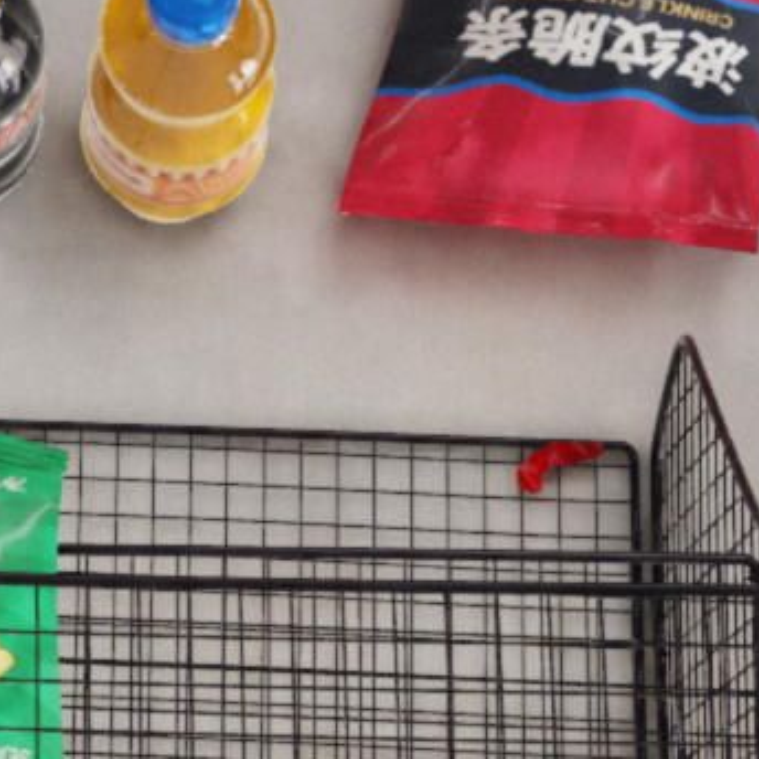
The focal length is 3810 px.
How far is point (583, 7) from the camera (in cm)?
129.9
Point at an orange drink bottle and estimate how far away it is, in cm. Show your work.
Location: (219, 91)
Endpoints: (88, 72), (271, 101)
Size in pixels = √((271 − 88)² + (101 − 72)²) = 185 px
True size ≈ 6.1 cm
Depth = focal length × true size / size in pixels = 3810 × 6.1 / 185 = 125.6 cm
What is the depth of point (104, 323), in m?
1.314
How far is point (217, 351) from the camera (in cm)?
131.2
